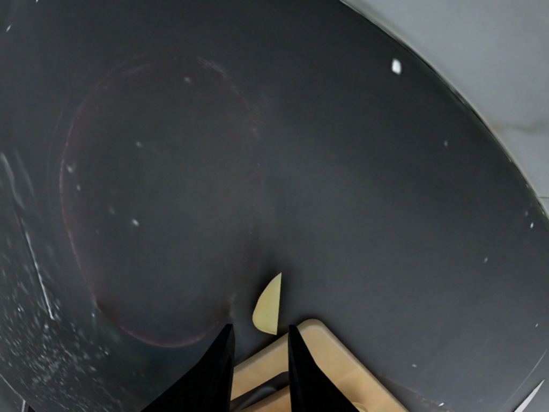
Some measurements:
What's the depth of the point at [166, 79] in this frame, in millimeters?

It's roughly 171 mm from the lens.

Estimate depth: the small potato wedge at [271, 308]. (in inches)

Depth: 6.8 in.

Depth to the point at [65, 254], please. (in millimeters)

Maybe 178 mm.

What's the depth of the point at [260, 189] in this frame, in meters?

0.176 m from the camera.

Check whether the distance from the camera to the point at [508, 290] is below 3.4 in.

no

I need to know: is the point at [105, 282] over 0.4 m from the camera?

no

